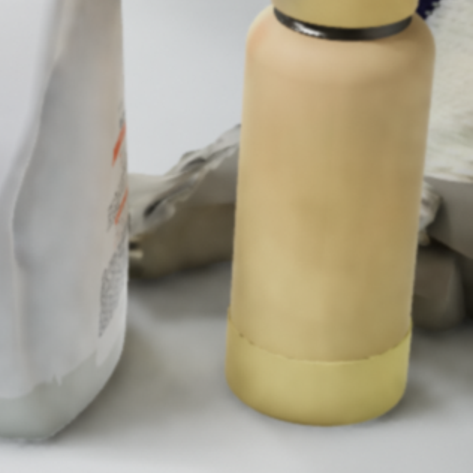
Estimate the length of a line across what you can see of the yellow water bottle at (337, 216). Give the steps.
Actual span ≈ 8.9 cm
Edges: (236, 210), (418, 222)
Span in the image = √((418 − 236)² + (222 − 210)²) = 182 px
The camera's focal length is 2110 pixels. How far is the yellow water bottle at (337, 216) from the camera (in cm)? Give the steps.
Depth = focal length × actual span / span in the image = 2110 × 8.9 / 182 = 103.2 cm
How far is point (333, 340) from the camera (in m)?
1.04
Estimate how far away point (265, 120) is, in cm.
101.0
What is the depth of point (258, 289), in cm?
104.9
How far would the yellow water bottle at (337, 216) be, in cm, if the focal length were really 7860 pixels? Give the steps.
Depth = focal length × actual span / span in the image = 7860 × 8.9 / 182 = 384.4 cm
